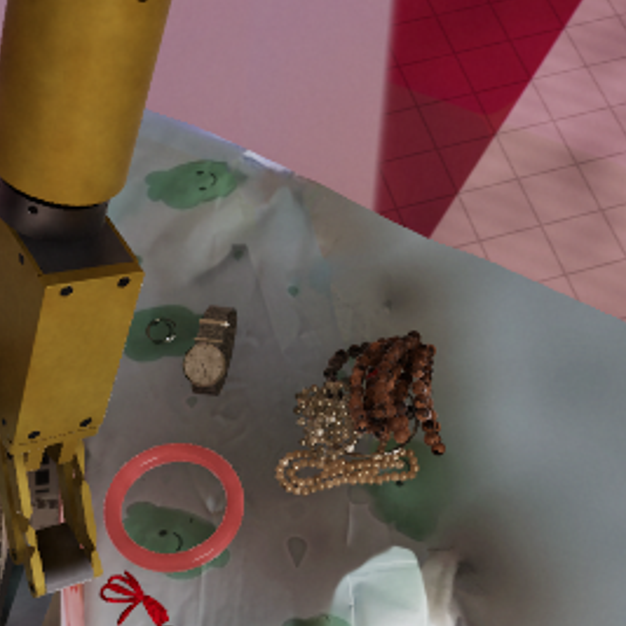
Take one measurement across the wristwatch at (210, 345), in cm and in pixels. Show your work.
True size ≈ 5.8 cm
Edges: (198, 393), (220, 307)
Size in the image = √((220 - 198)² + (393 - 307)²) = 89 px
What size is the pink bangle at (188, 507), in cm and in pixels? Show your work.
True size ≈ 8.5 cm
Edges: (103, 507), (243, 507)
Size in the image = 243 - 103 = 140 px
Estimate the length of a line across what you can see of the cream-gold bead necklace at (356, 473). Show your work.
True size ≈ 8.5 cm
Edges: (277, 473), (414, 473)
Size in the image = 414 - 277 = 137 px
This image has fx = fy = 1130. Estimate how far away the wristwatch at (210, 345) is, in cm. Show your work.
Depth = focal length × true size / size in the image = 1130 × 5.8 / 89 = 73.6 cm
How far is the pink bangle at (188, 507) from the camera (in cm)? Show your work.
Depth = focal length × true size / size in the image = 1130 × 8.5 / 140 = 68.6 cm
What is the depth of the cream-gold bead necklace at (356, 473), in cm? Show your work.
Depth = focal length × true size / size in the image = 1130 × 8.5 / 137 = 70.1 cm
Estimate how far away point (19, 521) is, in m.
0.484
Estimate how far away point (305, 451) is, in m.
0.709
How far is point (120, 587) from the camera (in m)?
0.658
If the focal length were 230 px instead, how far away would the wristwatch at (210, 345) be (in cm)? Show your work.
Depth = focal length × true size / size in the image = 230 × 5.8 / 89 = 15.0 cm
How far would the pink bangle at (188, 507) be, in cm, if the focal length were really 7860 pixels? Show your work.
Depth = focal length × true size / size in the image = 7860 × 8.5 / 140 = 477.2 cm
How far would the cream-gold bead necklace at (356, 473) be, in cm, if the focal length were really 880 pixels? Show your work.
Depth = focal length × true size / size in the image = 880 × 8.5 / 137 = 54.6 cm
